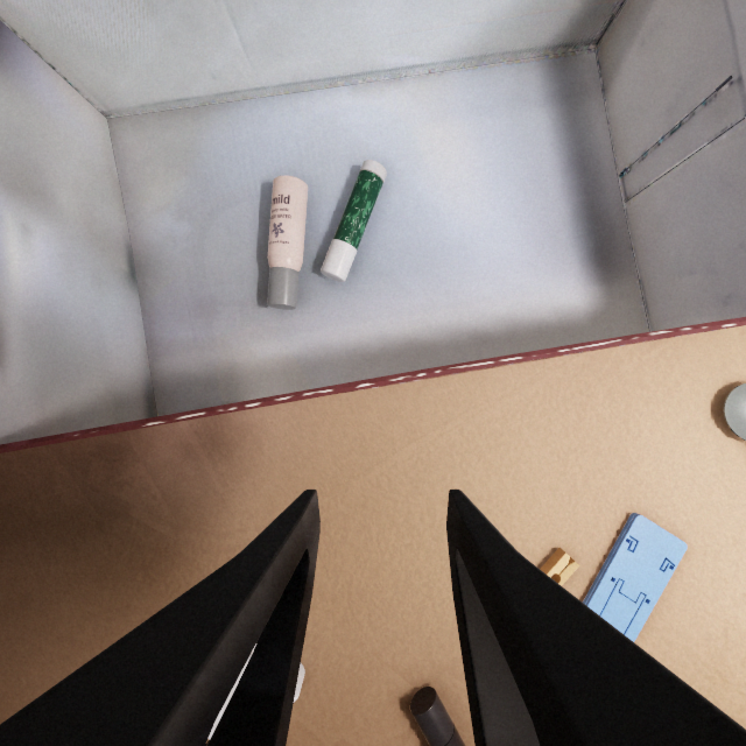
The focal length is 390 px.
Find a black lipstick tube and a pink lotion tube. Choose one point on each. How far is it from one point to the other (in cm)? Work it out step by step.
Black lipstick tube: at (431, 715), depth ≈ 21.7 cm
Pink lotion tube: at (284, 240), depth ≈ 21.5 cm
Gap across the image ≈ 27.6 cm
Depth gap = 21.7 − 21.5 = 0.2 cm
Total distance = √(gap across the image² + depth gap²) = √(27.6² + 0.2²) = 27.6 cm
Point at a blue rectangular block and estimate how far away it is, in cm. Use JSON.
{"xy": [638, 570], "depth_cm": 23.3}
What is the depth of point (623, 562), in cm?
23.3
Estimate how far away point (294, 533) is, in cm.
8.1
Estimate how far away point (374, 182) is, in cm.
22.2
